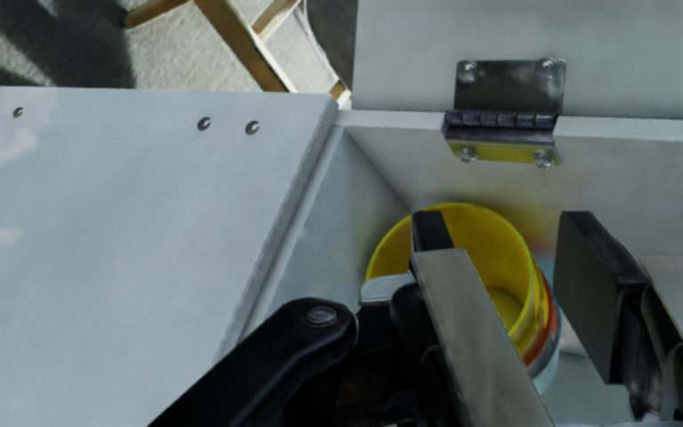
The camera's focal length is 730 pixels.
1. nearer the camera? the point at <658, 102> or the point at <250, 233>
the point at <658, 102>
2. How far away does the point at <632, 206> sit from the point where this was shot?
about 0.293 meters
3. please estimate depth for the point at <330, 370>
about 0.119 meters
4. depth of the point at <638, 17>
about 0.259 meters
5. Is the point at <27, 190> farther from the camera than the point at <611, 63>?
yes
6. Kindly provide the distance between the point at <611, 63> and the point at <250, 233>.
about 0.154 meters
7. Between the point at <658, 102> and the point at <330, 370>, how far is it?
about 0.189 meters
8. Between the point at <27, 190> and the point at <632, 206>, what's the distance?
about 0.306 meters
